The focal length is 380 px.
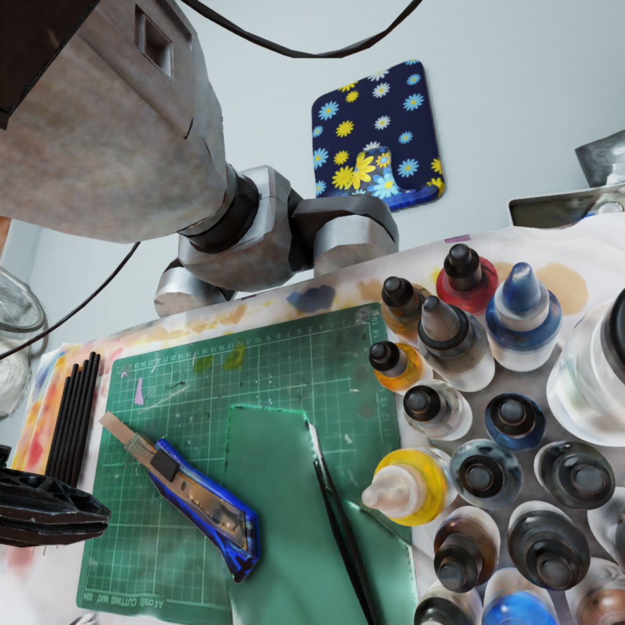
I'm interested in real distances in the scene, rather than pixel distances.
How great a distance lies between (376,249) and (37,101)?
10.92 inches

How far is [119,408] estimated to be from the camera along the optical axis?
38.6cm

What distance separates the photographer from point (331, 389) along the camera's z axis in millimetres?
288

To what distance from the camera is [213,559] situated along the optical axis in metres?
0.29

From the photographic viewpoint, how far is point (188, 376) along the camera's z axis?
1.172 ft

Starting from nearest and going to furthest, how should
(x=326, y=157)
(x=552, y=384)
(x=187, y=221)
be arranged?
1. (x=552, y=384)
2. (x=187, y=221)
3. (x=326, y=157)

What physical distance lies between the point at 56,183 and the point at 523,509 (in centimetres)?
31.7

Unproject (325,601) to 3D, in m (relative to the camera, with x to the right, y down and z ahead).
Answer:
(0.008, 0.185, 0.245)

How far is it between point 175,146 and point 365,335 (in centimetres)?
18.2

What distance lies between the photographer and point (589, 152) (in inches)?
33.33

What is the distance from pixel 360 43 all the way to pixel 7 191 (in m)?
0.24

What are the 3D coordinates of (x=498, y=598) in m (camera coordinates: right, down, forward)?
(0.083, 0.128, 0.171)

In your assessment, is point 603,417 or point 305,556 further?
point 305,556

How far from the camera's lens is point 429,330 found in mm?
155

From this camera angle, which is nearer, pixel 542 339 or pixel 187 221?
pixel 542 339

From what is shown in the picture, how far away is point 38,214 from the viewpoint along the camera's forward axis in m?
0.27

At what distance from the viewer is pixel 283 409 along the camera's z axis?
0.30 meters

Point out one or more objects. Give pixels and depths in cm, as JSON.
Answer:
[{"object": "blue utility knife", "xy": [227, 533], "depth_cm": 27.4}, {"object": "flowered rectangular slab", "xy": [351, 126], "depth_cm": 130.3}]
